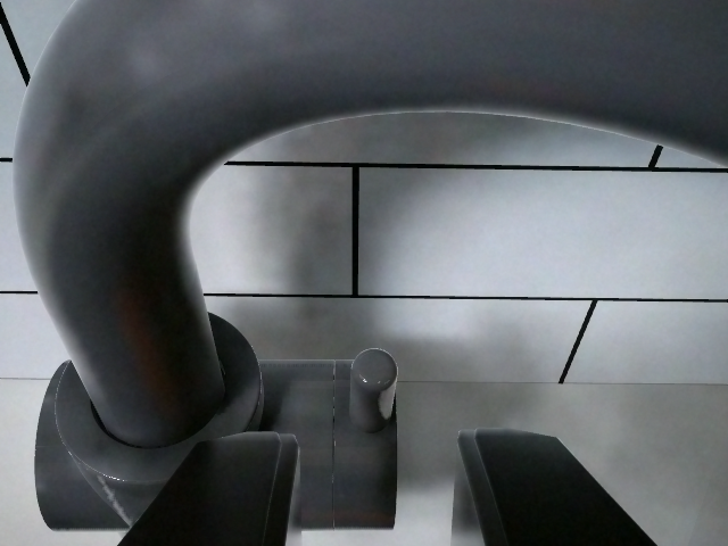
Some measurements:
Is distance camera to the surface at 125,287 smaller than 15 cm? Write 1 for yes and 0 for no. 1
Estimate depth: the surface at 224,90. Maybe 5.9 cm.
I want to know how far the surface at 567,211 is from the camera. Its depth is about 13.8 cm.
Which one is more in the foreground, the surface at 344,520 or the surface at 129,309? The nearer one is the surface at 129,309.
Of the surface at 107,506 and the surface at 170,520, is the latter farther from the camera? Write 1 for yes and 0 for no. 0
How much distance lies between the surface at 567,211 and the surface at 129,309, point to point? It's about 7.9 cm.
Distance from the surface at 224,90 to the surface at 107,506? 9.7 cm or so.
